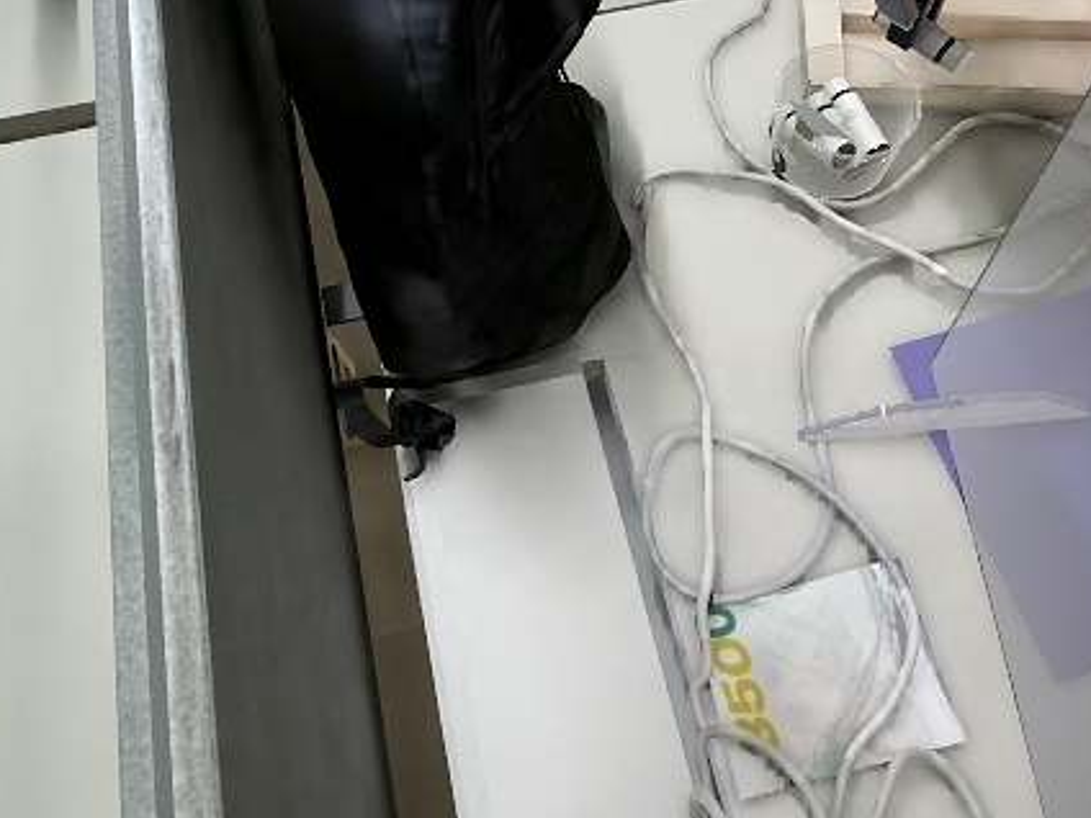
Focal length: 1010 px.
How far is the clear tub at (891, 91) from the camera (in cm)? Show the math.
Physical size ≈ 12.8 cm
Opposite edges: (845, 43), (845, 197)
Size in pixels = 197 - 43 = 154 px
Depth = focal length × physical size / size in pixels = 1010 × 12.8 / 154 = 83.9 cm
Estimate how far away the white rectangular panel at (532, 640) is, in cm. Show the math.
Physical size ≈ 13.0 cm
Opposite edges: (463, 655), (648, 616)
Size in pixels = √((648 - 463)² + (655 - 616)²) = 189 px
Depth = focal length × physical size / size in pixels = 1010 × 13.0 / 189 = 69.5 cm
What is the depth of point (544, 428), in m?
0.767
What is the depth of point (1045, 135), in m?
0.874
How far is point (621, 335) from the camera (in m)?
0.801
